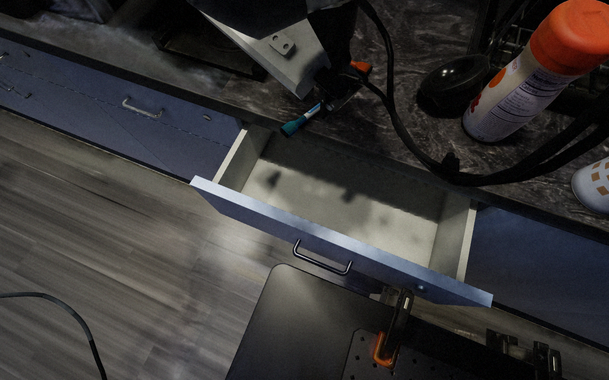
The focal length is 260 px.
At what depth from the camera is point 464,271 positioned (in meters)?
0.403

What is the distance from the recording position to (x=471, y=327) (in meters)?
1.073

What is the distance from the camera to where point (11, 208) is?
4.267 ft

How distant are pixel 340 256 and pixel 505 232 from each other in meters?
0.315

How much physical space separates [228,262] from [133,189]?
2.100 feet

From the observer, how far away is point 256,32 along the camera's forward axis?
10.6 cm

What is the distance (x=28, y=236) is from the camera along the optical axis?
4.095 feet

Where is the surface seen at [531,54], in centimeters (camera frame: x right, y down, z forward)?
(25.0, -14.9, 28.5)

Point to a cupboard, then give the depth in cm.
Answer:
[208,157], 79.0 cm

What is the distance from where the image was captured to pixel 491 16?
481 millimetres

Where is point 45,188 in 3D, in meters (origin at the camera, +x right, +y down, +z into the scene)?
(-1.336, -0.006, 1.336)

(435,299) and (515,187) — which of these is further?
(435,299)

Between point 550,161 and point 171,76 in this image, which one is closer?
point 550,161

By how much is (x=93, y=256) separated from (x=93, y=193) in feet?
1.078

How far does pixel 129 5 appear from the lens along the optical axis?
0.534 metres

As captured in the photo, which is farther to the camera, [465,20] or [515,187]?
[465,20]

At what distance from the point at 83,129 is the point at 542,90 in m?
1.481

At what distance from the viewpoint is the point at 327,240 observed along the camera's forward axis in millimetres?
396

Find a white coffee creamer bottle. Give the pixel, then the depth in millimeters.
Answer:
[520, 88], 309 millimeters
